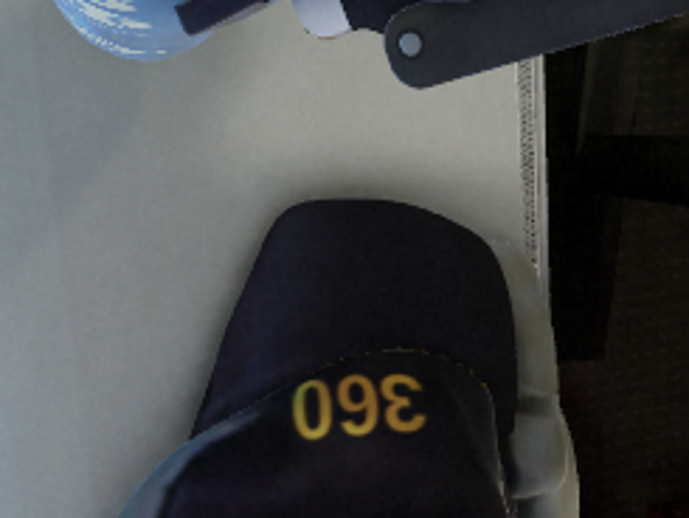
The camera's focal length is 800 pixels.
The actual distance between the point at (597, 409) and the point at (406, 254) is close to 111.8 cm.
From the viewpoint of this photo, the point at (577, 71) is 118.3 cm away.
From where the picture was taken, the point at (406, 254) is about 37.4 cm away.
